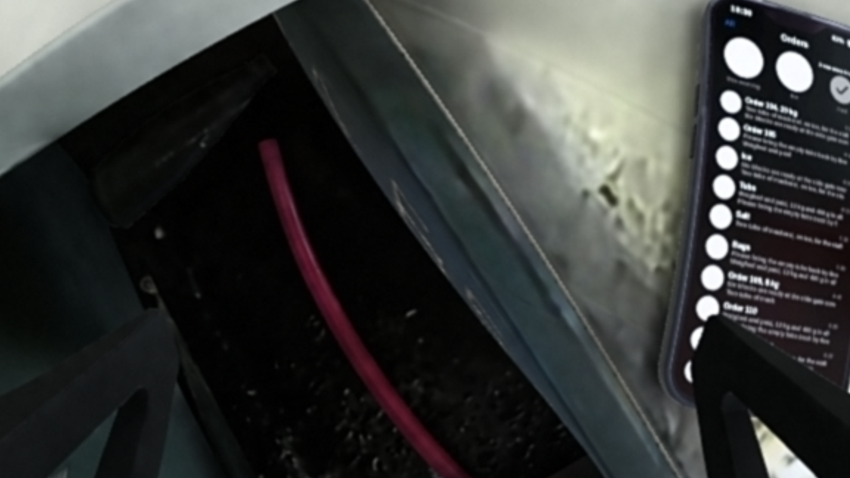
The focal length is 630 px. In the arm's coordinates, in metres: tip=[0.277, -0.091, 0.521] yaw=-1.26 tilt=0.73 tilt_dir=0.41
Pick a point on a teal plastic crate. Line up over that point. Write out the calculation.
Teal plastic crate: at (521, 300)
Going straight down, the gripper lands at: (471, 316)
Error right in the image ≈ 0.021 m
Error up in the image ≈ 0.010 m
Image right, in the arm's axes = (cos(yaw), sin(yaw)) = (cos(-1.26), sin(-1.26)) = (0.306, -0.952)
Image up, in the arm's axes = (-sin(yaw), cos(yaw)) = (0.952, 0.306)
Move = error right * image right + error up * image up = 0.021 * (0.306, -0.952) + 0.010 * (0.952, 0.306) = (0.016, -0.017) m
Goal = tip + move = (0.277, -0.091) + (0.016, -0.017) = (0.293, -0.108) m
Distance to move = sqrt(0.016^2 + (-0.017)^2) = 0.023 m
Lined up before the move (within 0.02 m)? 0.023 >= 0.02, so no
